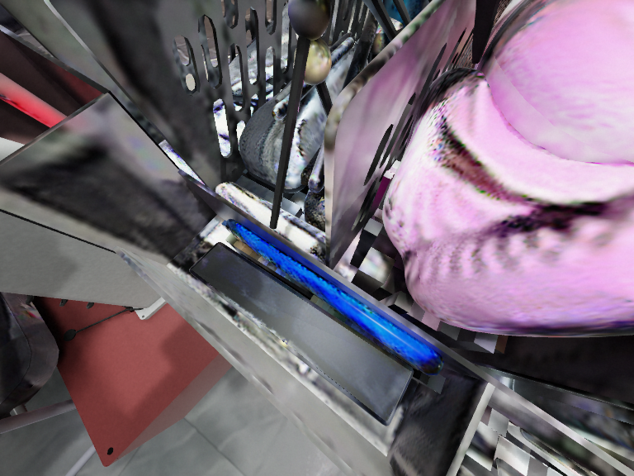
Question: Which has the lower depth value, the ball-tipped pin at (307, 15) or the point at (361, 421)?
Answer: The ball-tipped pin at (307, 15)

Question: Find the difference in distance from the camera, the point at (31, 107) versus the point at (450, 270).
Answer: 3.6 cm

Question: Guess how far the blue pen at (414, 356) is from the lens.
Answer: 7.0 cm

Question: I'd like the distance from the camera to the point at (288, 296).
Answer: 8.7 cm

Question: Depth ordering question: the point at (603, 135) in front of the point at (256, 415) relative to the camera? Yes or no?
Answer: Yes

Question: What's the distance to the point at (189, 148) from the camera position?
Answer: 9.5 cm

